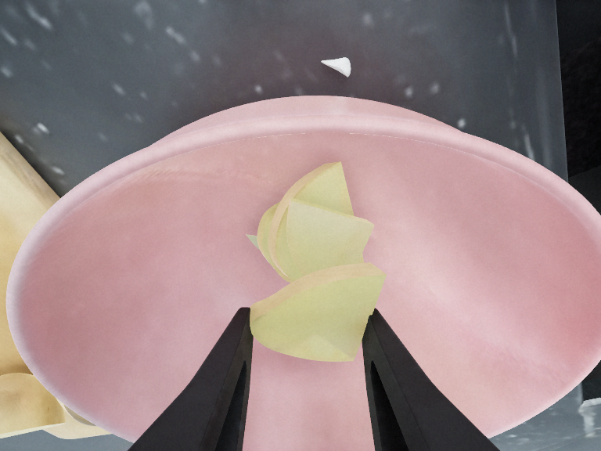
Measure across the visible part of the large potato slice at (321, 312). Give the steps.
Actual size: about 3.7 cm
Edge pixels: (250, 312), (373, 312)
Apparent size = 373 - 250 = 123 px
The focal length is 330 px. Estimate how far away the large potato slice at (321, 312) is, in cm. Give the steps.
Distance from the camera = focal length * actual size / apparent size = 330 * 3.7 / 123 = 9.9 cm
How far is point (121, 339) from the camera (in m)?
0.118
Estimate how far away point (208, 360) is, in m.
0.078
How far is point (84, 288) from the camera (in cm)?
9.7
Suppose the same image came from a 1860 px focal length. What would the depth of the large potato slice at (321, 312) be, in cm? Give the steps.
Distance from the camera = focal length * actual size / apparent size = 1860 * 3.7 / 123 = 56.0 cm
